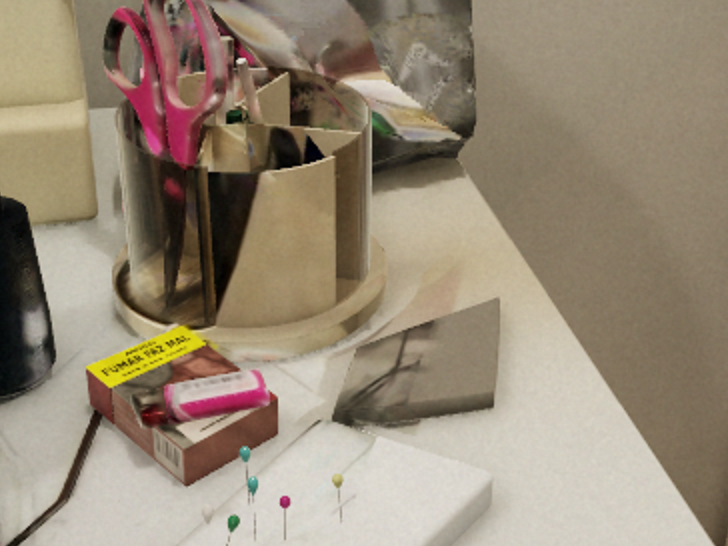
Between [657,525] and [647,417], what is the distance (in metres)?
0.775

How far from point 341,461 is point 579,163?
0.622 m

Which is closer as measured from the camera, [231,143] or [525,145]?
[231,143]

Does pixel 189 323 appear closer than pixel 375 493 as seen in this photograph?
No

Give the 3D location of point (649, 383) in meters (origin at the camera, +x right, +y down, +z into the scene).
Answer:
(0.316, 0.122, 1.306)

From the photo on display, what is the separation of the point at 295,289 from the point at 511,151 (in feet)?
1.564

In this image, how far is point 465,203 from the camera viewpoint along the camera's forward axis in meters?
0.858

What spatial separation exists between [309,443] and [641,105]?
2.106ft

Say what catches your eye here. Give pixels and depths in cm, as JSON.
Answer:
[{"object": "pink lighter", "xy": [151, 405], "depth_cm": 60.4}, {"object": "pink handled scissors", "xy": [177, 141], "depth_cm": 68.4}]

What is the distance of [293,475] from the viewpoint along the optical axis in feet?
1.893

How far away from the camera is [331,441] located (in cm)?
59.8

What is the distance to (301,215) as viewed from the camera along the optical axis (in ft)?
2.167

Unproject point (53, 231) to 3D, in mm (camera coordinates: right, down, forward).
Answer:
(-208, -28, 818)

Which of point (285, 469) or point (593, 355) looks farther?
point (593, 355)

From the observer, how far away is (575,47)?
3.501 feet

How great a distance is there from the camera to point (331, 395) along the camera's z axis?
2.186 ft

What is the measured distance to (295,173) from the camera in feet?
2.117

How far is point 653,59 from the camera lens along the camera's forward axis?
109.2 centimetres
